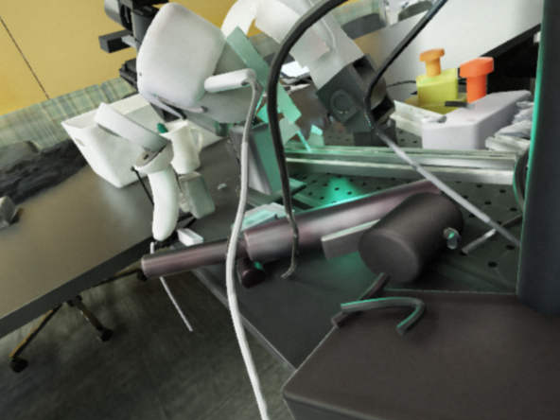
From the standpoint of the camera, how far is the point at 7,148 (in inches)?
64.85

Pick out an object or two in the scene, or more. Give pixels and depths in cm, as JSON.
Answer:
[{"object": "white vr controller", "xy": [159, 181], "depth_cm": 44.3}]

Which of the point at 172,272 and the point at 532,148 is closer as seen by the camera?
the point at 532,148

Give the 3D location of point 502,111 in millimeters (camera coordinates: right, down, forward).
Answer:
(254, -113, 387)

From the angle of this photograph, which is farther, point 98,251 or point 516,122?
point 98,251

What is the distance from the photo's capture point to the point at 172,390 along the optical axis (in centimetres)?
119.5

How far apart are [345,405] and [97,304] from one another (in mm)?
1886

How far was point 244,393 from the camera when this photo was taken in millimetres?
1108

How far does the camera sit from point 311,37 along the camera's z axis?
16.69 inches

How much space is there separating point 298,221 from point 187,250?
115 mm

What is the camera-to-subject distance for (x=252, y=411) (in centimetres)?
105.2

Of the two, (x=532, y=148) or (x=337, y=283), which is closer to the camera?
(x=532, y=148)

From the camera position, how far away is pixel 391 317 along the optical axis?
0.208 m

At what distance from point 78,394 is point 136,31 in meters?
1.293

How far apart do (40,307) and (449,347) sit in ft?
1.915

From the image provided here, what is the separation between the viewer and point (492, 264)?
0.262m

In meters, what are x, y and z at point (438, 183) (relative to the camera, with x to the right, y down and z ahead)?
(0.096, -0.016, 0.207)

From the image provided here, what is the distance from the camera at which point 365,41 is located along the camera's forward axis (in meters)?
2.069
